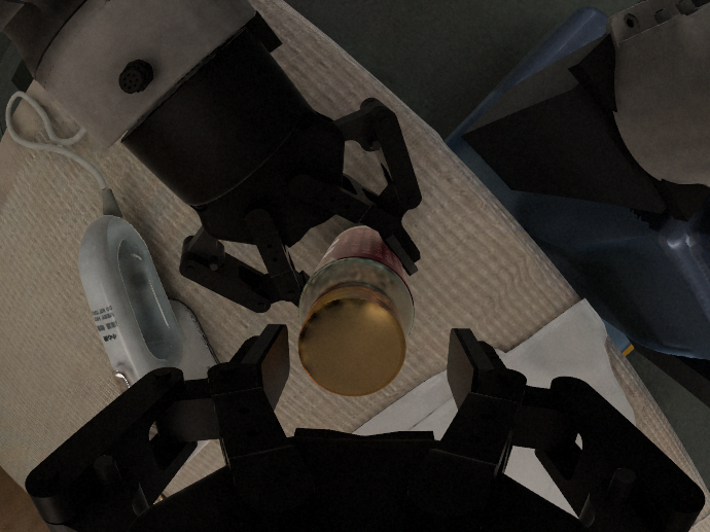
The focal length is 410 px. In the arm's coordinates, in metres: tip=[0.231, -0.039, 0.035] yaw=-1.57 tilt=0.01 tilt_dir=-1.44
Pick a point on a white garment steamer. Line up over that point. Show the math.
White garment steamer: pixel (141, 319)
Where the gripper would land: (368, 340)
Gap right in the picture: about -0.183 m
Gap up in the picture: about -0.041 m (measured in the arm's xy plane; from this camera angle, the point appears above the landing spot)
Picture right, in the arm's axes = (cos(yaw), sin(yaw)) = (cos(-1.57), sin(-1.57)) = (0.001, -1.000)
Picture up, in the arm's axes = (-sin(yaw), cos(yaw)) = (1.000, 0.001)
Move = gap right * picture right + gap up * picture up = -0.183 * (0.001, -1.000) + (-0.041) * (1.000, 0.001) = (-0.041, 0.183) m
New position = tip + move = (0.231, -0.039) + (-0.041, 0.183) = (0.190, 0.144) m
Length of the move = sqrt((-0.041)^2 + 0.183^2) = 0.188 m
Lined up to begin with (within 0.02 m)? 0.188 >= 0.02, so no
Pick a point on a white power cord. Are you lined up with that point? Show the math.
White power cord: pixel (87, 166)
Where the gripper would land: (368, 340)
Gap right in the picture: about -0.219 m
Gap up in the picture: about 0.083 m
Picture right, in the arm's axes = (cos(yaw), sin(yaw)) = (cos(-1.57), sin(-1.57)) = (0.001, -1.000)
Picture up, in the arm's axes = (-sin(yaw), cos(yaw)) = (1.000, 0.001)
Move = gap right * picture right + gap up * picture up = -0.219 * (0.001, -1.000) + 0.083 * (1.000, 0.001) = (0.083, 0.219) m
New position = tip + move = (0.231, -0.039) + (0.083, 0.219) = (0.314, 0.180) m
Length of the move = sqrt(0.083^2 + 0.219^2) = 0.234 m
Lined up (within 0.02 m)? 0.234 >= 0.02, so no
